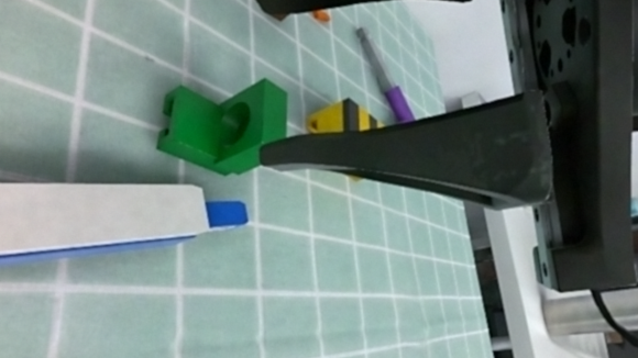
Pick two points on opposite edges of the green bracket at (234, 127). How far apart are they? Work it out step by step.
Actual size ≈ 6.1 cm
Edge pixels: (158, 134), (286, 123)
Apparent size = √((286 − 158)² + (134 − 123)²) = 128 px
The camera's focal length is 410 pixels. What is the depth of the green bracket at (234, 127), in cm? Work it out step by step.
Depth = focal length × actual size ÷ apparent size = 410 × 6.1 ÷ 128 = 19.5 cm
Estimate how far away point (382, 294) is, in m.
0.331
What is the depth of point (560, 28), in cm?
11.2
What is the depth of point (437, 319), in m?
0.401
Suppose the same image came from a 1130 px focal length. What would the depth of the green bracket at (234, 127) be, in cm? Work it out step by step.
Depth = focal length × actual size ÷ apparent size = 1130 × 6.1 ÷ 128 = 53.9 cm
